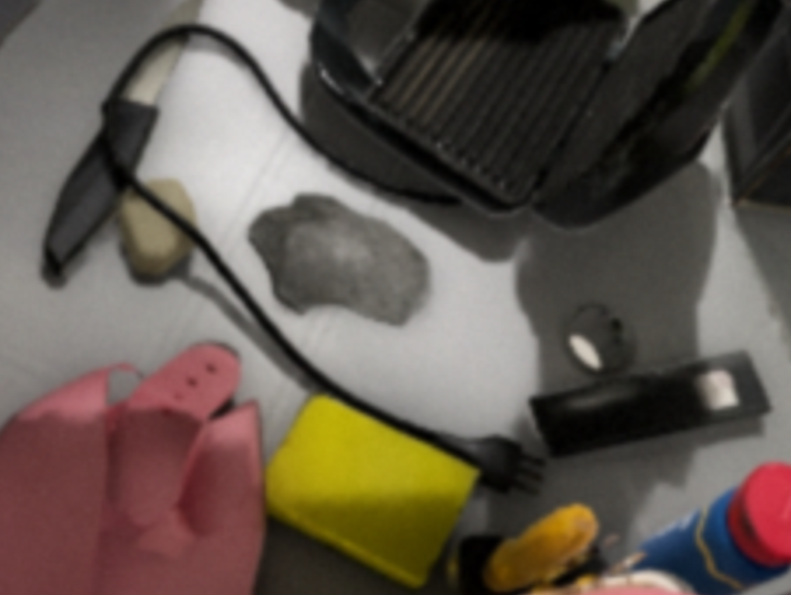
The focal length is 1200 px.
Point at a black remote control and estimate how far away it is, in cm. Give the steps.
Location: (565, 411)
Edges: (643, 371), (657, 440)
Span in the image = √((657 - 643)² + (440 - 371)²) = 70 px
Physical span ≈ 4.7 cm
Depth = focal length · physical span / span in the image = 1200 · 4.7 / 70 = 80.6 cm
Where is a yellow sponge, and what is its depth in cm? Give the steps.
Location: (316, 481)
Edges: (280, 448), (447, 533)
Span in the image = √((447 - 280)² + (533 - 448)²) = 187 px
Physical span ≈ 11.2 cm
Depth = focal length · physical span / span in the image = 1200 · 11.2 / 187 = 71.9 cm
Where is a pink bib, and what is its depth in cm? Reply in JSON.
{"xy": [148, 547], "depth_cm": 65.2}
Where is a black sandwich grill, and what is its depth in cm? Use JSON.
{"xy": [544, 75], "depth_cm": 89.2}
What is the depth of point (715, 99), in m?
0.69
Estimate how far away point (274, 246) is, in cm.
78.3
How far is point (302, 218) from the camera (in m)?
0.80
